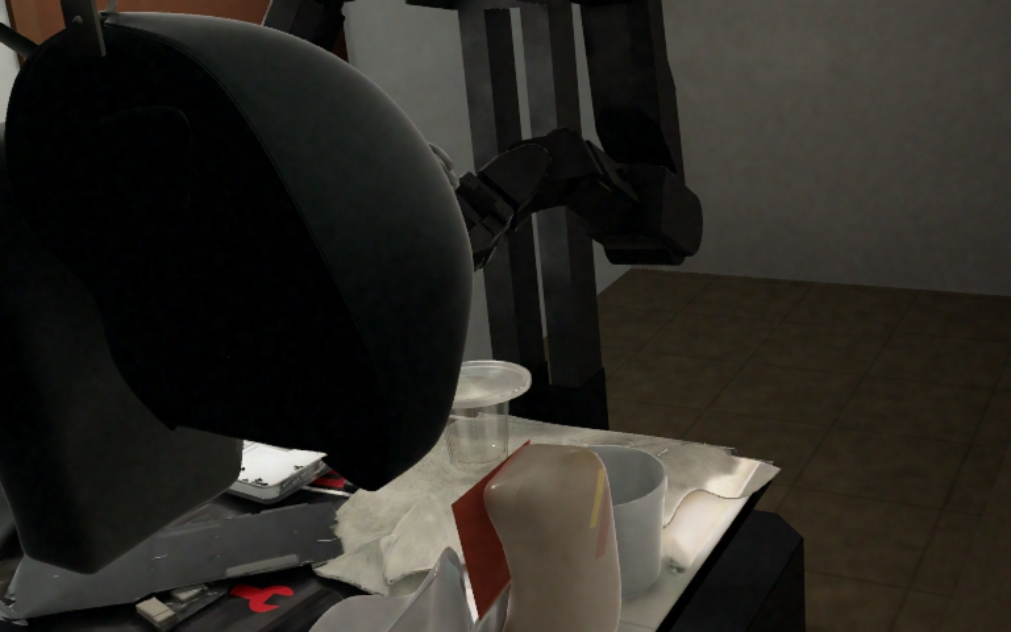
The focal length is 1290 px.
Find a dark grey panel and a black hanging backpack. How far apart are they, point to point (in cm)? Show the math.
Dark grey panel: pixel (179, 551), depth ~ 117.6 cm
Black hanging backpack: pixel (290, 262), depth ~ 93.0 cm
Offset across the image ~ 28.9 cm
Depth offset = 117.6 - 93.0 = 24.6 cm
Distance = sqrt(offset across the image**2 + depth offset**2) = sqrt(28.9**2 + 24.6**2) = 38.0 cm
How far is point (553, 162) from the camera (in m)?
1.363
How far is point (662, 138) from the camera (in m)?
1.558
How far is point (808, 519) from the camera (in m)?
2.588
